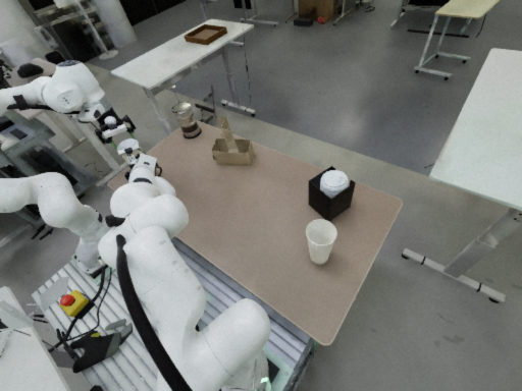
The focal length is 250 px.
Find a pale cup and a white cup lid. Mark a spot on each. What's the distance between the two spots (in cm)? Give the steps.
Pale cup: at (326, 236), depth: about 81.5 cm
White cup lid: at (338, 182), depth: about 85.7 cm
Offset in the image plane: about 18.3 cm
Depth offset = 85.7 - 81.5 = 4.2 cm
Straight-line distance = sqrt(offset in the image plane^2 + depth offset^2) = sqrt(18.3^2 + 4.2^2) = 18.8 cm
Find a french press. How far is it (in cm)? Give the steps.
Location: (191, 121)
Opposite edges: (184, 114), (194, 138)
Apparent size = sqrt((194 - 184)^2 + (138 - 114)^2) = 26 px
Real size: about 14.2 cm
Depth = focal length * real size / apparent size = 250 * 14.2 / 26 = 136.5 cm
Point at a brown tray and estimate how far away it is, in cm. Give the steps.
Location: (204, 32)
Opposite edges: (191, 42), (220, 26)
Apparent size = sqrt((220 - 191)^2 + (42 - 26)^2) = 33 px
Real size: about 31.5 cm
Depth = focal length * real size / apparent size = 250 * 31.5 / 33 = 238.6 cm
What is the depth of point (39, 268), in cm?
208.2
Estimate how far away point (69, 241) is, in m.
2.21
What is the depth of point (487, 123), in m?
1.14
